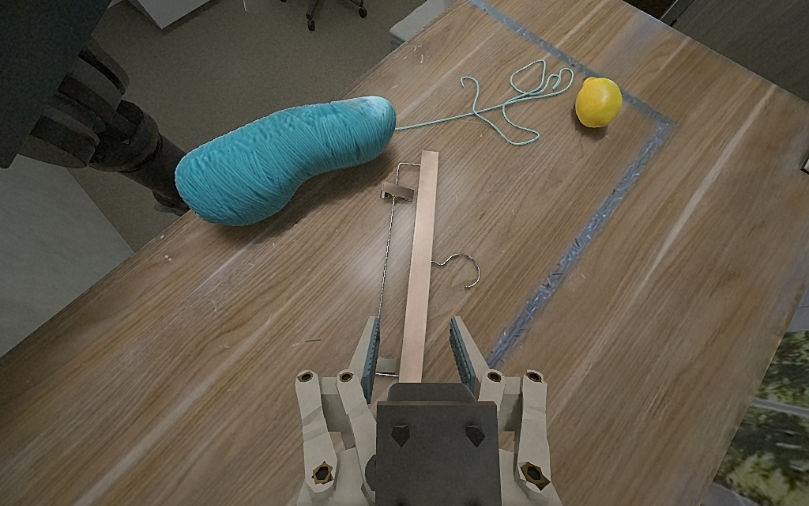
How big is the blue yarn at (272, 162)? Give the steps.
True span ≈ 27.8 cm
Opposite edges: (186, 203), (395, 106)
Span in pixels = sqrt((395 - 186)^2 + (203 - 106)^2) = 230 px
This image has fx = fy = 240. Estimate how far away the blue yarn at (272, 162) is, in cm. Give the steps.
Depth = focal length * true span / span in pixels = 240 * 27.8 / 230 = 29.0 cm
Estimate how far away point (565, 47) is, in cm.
46.6
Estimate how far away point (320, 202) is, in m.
0.375
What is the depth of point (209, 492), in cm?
27.8
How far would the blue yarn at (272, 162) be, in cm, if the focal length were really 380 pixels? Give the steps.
Depth = focal length * true span / span in pixels = 380 * 27.8 / 230 = 45.9 cm
